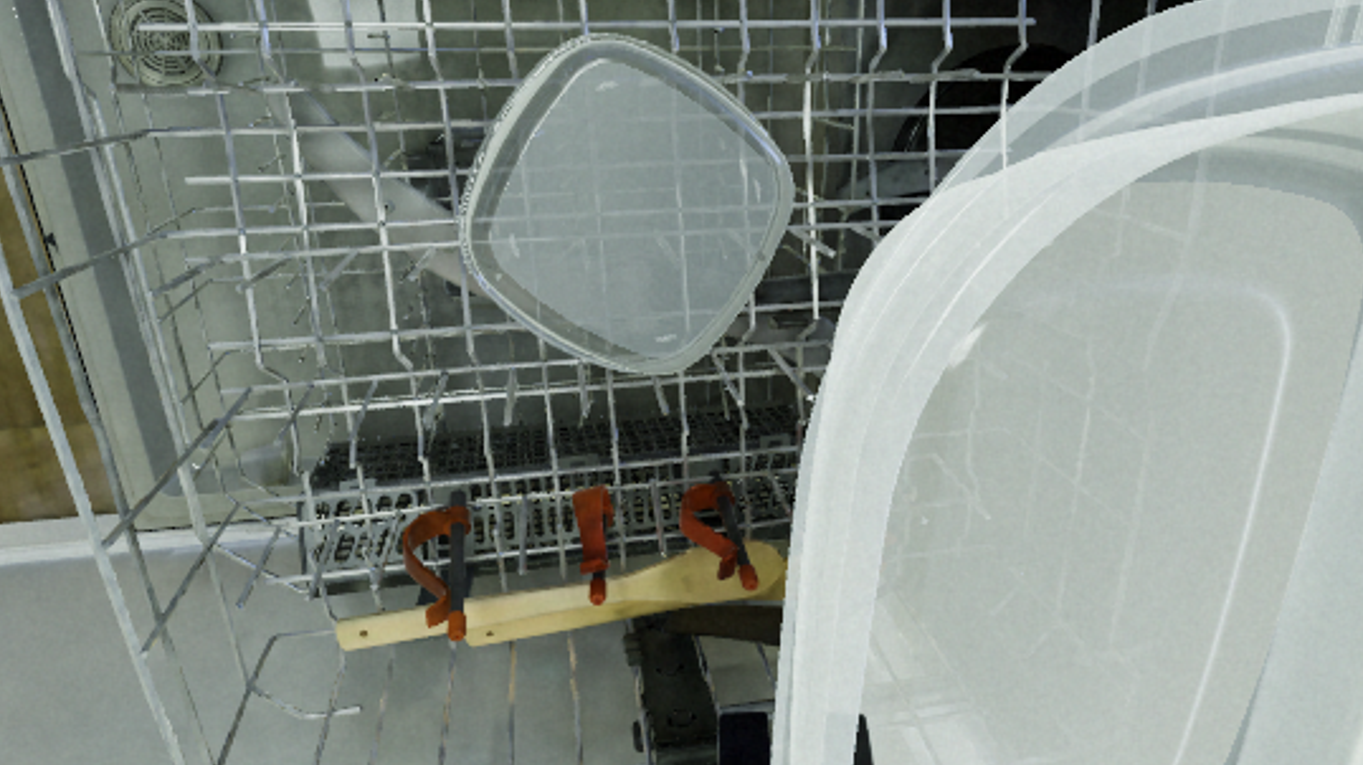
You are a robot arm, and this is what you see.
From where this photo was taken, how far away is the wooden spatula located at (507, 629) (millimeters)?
roughly 628 mm
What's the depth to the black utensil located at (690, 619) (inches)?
roughly 25.1 in
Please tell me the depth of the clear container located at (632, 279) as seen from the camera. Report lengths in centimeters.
roughly 45.1 cm
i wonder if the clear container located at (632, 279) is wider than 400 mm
no
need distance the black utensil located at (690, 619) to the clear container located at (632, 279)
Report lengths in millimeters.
roughly 282 mm
